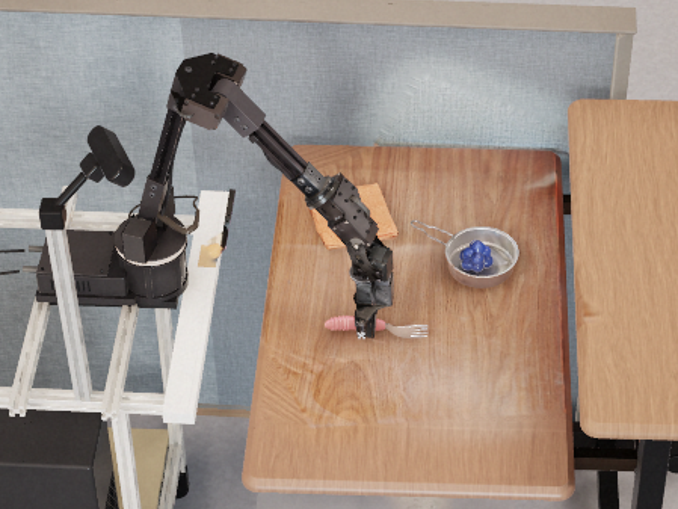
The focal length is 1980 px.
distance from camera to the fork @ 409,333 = 2.60 m
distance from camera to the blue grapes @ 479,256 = 2.68 m
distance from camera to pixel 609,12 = 2.74 m
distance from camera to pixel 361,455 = 2.47 m
